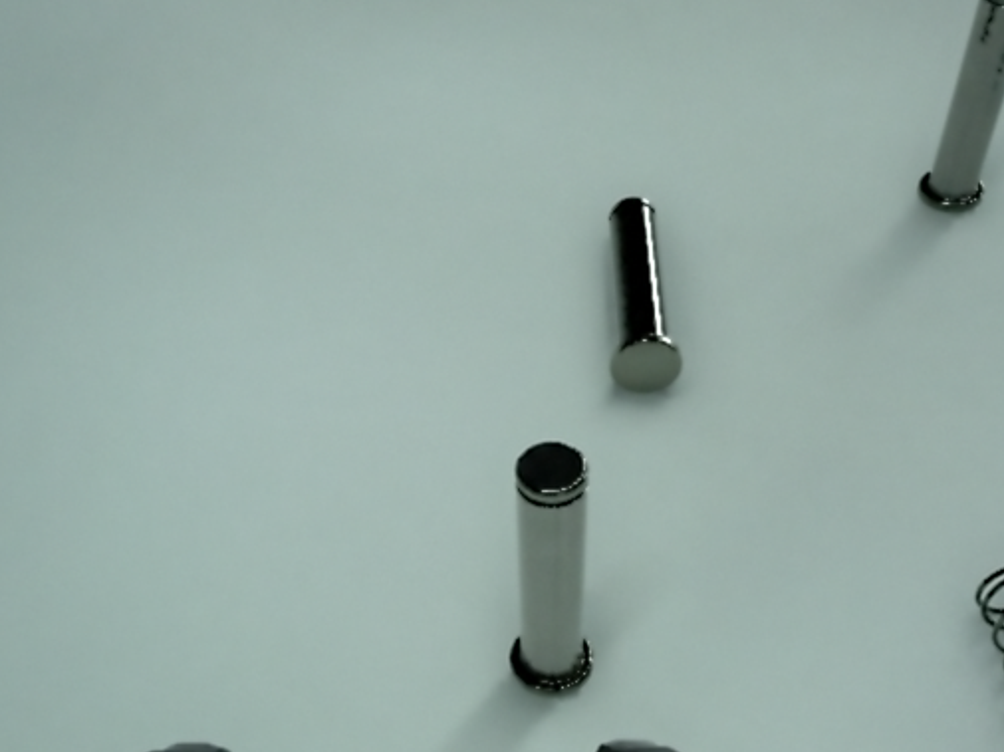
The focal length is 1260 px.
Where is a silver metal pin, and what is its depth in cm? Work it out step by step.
Position in the image: (534, 653)
Edges: (517, 570), (584, 570)
Span in the image = 584 - 517 = 67 px
Physical span: about 1.2 cm
Depth = focal length * physical span / span in the image = 1260 * 1.2 / 67 = 22.6 cm
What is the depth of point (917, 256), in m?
0.316
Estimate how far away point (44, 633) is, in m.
0.260
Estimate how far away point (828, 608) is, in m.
0.252
